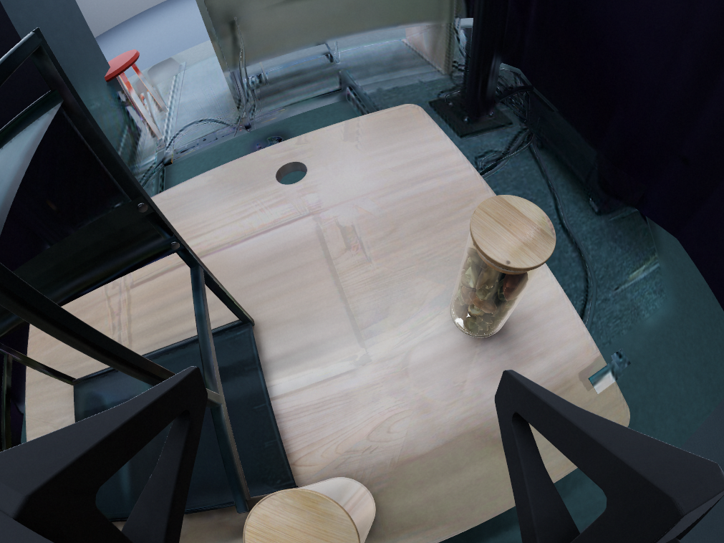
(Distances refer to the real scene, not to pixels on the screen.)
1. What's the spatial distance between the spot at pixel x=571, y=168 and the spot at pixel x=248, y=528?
about 58.0 inches
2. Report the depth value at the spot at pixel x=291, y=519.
about 6.3 inches
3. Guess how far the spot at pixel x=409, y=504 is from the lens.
about 11.3 inches
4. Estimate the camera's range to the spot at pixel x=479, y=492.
about 11.2 inches
